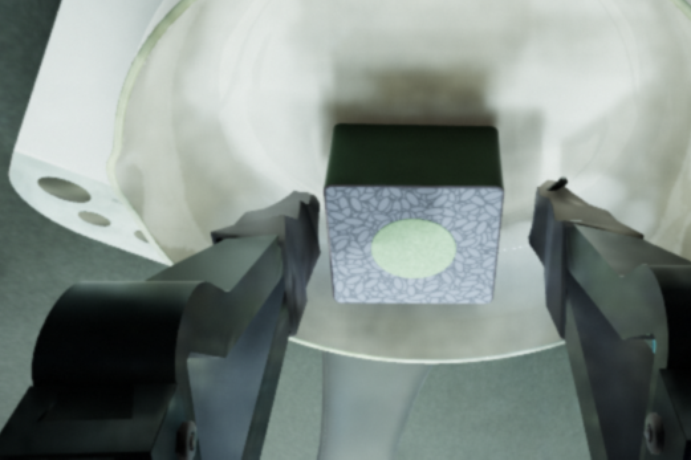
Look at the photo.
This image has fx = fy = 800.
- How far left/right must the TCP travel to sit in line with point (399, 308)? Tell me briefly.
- About 0.7 centimeters left, I think.
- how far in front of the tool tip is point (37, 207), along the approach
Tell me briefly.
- Approx. 3.3 centimeters.
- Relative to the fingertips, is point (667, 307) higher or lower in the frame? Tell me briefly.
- Point (667, 307) is lower in the frame.
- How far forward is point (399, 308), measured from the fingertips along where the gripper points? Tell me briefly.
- About 1.0 centimeters, forward only.
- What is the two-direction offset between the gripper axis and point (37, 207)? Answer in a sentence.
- It's 10.6 centimeters left and 1.5 centimeters down in the gripper's frame.
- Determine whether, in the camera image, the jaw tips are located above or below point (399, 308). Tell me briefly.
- The jaw tips appear above point (399, 308) in the camera image.
